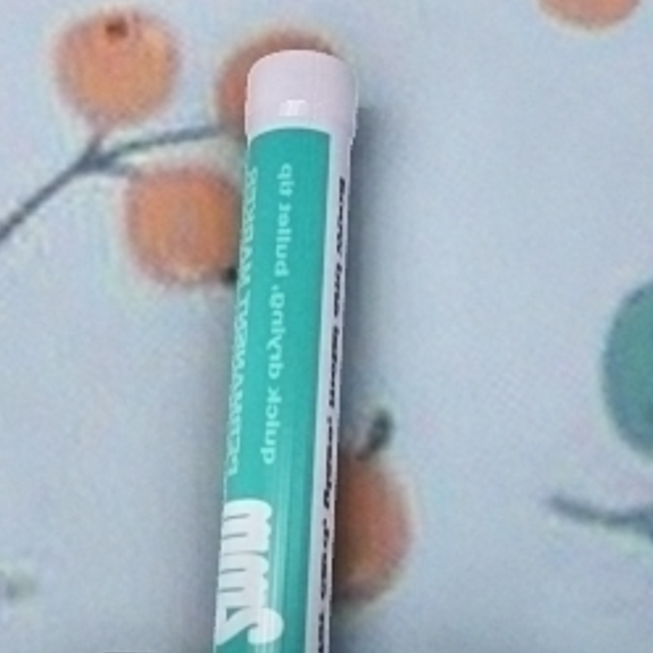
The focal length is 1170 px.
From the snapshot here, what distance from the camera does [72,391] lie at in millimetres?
182

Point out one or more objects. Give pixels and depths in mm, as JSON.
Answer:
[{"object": "white teal marker", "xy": [277, 401], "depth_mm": 166}]

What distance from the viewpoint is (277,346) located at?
0.554 ft

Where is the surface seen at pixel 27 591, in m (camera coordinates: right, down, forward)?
(-0.045, 0.039, 0.172)

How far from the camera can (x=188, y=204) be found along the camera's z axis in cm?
19.3

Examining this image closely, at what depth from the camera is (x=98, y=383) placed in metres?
0.183

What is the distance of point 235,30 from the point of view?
204 mm

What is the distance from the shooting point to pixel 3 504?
17.6 centimetres

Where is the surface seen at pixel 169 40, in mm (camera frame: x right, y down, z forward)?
(-26, -48, 203)

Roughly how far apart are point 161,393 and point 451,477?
0.047 meters

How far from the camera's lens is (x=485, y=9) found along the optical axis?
0.681ft

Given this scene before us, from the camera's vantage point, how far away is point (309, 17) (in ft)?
0.675
